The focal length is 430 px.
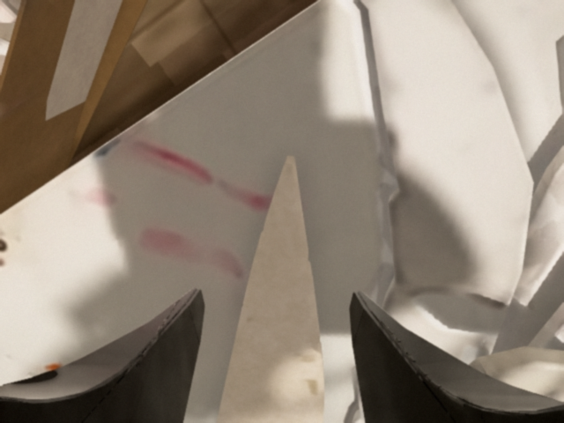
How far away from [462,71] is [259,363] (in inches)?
5.81

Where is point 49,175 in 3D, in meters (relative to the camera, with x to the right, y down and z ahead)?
(-0.344, -0.053, 0.639)

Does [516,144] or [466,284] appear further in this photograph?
[466,284]

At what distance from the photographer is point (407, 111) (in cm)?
14.2

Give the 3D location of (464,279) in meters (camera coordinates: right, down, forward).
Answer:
(0.069, 0.026, 0.162)

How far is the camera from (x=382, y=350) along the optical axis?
0.356 ft

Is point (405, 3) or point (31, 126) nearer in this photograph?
point (405, 3)

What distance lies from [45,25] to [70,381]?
17.75 inches

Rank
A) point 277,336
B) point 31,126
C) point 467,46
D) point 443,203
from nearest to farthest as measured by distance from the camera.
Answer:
point 467,46 → point 443,203 → point 277,336 → point 31,126

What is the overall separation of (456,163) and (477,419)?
0.100 metres

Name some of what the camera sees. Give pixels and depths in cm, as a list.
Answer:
- long beige foam offcut [263,389]: 20.7 cm

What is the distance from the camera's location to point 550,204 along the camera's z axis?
15.4 cm

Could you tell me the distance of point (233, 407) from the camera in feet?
0.702

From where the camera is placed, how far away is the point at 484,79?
132 millimetres

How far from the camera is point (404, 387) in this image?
0.304 feet

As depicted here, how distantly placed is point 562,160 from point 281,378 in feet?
0.483

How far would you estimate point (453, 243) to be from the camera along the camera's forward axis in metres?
0.157

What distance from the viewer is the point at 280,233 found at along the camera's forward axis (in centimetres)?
17.0
